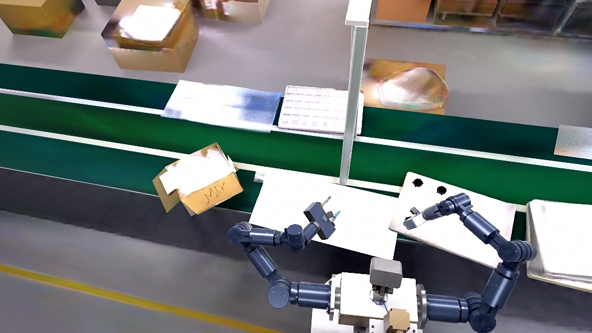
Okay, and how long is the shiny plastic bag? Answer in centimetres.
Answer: ~44 cm
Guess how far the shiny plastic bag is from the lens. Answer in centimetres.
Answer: ~252 cm
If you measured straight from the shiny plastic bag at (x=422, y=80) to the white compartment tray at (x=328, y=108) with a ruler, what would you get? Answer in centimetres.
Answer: ~68 cm
